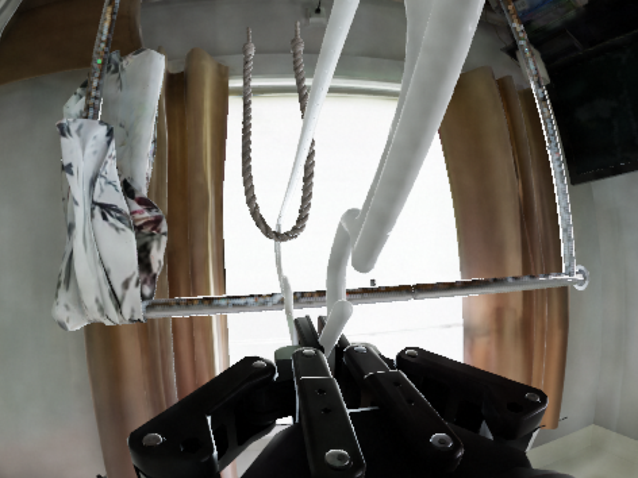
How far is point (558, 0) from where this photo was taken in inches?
46.04

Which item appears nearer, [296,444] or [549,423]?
[296,444]

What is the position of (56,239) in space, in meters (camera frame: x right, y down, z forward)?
(-1.096, -0.028, 1.232)

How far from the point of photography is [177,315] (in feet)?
1.222

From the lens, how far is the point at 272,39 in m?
1.511

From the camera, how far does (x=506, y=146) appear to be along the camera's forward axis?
4.471ft

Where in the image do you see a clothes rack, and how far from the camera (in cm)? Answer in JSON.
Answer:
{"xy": [529, 282], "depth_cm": 46.0}

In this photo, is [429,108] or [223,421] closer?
[429,108]

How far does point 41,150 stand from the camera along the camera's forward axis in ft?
4.158

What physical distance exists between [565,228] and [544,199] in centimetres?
118.2

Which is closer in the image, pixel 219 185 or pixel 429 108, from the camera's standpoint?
pixel 429 108

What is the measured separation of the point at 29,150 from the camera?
1.256 metres

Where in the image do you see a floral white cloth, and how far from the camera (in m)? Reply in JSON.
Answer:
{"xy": [100, 289], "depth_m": 0.337}

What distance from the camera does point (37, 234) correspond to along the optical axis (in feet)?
3.998

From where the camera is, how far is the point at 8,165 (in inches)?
48.37

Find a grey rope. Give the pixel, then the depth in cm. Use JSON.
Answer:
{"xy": [245, 146], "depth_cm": 38.8}

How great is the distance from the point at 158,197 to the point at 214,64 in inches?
23.68

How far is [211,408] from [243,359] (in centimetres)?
2.9

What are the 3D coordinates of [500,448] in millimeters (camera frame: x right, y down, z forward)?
(50, 53, 76)

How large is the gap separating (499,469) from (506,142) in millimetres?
1571
